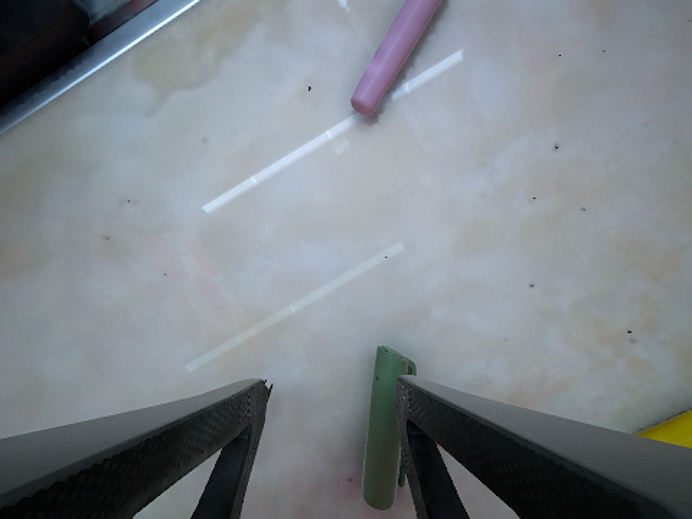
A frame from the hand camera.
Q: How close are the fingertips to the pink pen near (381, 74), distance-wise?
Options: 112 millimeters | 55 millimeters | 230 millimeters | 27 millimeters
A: 112 millimeters
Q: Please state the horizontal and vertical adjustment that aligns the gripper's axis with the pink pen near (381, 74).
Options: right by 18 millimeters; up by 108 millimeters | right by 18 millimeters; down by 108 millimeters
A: right by 18 millimeters; up by 108 millimeters
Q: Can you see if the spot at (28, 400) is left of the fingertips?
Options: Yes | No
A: Yes
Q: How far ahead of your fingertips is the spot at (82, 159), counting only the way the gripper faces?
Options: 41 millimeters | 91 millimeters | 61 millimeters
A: 41 millimeters
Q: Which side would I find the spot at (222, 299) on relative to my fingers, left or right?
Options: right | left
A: left
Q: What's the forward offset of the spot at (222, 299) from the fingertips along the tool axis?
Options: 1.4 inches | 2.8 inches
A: 1.4 inches
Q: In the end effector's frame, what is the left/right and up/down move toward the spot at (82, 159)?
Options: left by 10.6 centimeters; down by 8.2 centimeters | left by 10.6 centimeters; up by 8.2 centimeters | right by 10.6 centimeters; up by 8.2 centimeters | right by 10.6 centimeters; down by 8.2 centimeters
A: left by 10.6 centimeters; up by 8.2 centimeters
